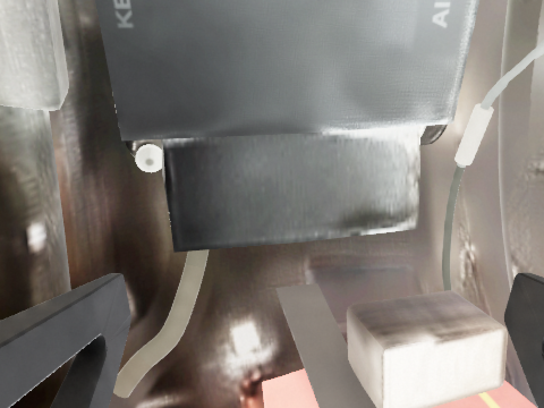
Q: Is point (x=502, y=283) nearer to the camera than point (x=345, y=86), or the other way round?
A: point (x=345, y=86)
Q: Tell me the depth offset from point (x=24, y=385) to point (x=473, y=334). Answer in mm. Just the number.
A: 81
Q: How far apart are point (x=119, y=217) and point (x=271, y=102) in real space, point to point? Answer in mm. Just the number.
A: 91
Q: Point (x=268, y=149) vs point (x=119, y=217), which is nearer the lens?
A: point (x=268, y=149)
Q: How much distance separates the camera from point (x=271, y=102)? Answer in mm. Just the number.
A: 139
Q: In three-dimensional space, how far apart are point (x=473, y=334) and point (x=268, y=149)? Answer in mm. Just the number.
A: 94
